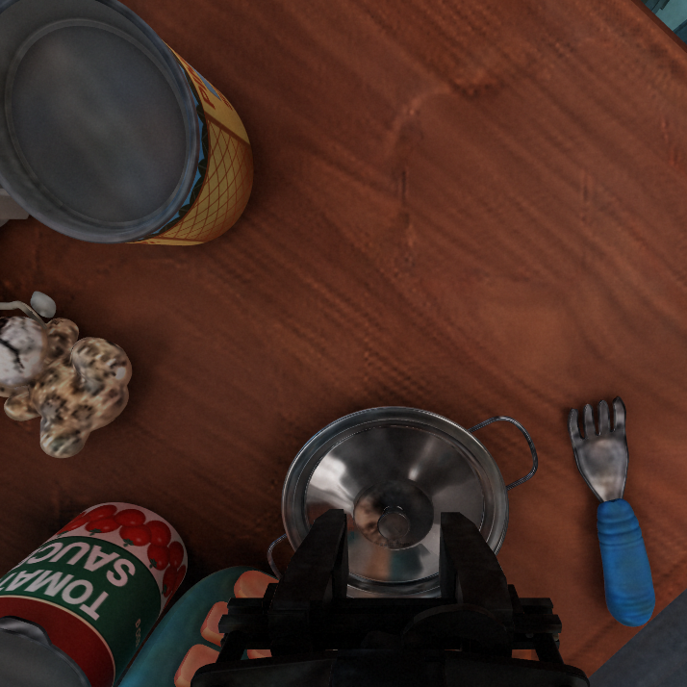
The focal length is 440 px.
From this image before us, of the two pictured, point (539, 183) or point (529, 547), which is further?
point (529, 547)

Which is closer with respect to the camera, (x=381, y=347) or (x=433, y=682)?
(x=433, y=682)

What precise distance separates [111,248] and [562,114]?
19.6 centimetres

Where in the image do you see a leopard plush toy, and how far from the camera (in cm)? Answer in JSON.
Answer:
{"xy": [57, 369], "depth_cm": 20.0}

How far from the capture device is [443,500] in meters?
0.181

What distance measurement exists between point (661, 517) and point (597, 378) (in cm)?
8.7

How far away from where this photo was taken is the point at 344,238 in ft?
0.652

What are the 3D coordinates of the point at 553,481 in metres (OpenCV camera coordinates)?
(0.107, 0.070, 0.207)

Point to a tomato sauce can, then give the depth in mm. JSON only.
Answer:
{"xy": [96, 592], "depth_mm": 183}

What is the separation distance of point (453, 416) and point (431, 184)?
0.103 metres

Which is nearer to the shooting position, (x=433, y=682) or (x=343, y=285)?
(x=433, y=682)

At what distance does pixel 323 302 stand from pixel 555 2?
143 mm

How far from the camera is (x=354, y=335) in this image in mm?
206

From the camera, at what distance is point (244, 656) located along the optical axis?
0.568 feet

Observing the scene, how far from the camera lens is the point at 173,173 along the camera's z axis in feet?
0.506

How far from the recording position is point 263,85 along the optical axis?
0.192 m

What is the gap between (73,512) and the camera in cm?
24.2

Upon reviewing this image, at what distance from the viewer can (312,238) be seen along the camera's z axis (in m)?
0.200

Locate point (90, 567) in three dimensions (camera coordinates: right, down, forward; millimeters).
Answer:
(-106, 96, 191)

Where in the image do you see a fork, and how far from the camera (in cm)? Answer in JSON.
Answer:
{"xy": [627, 556], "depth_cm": 19.2}
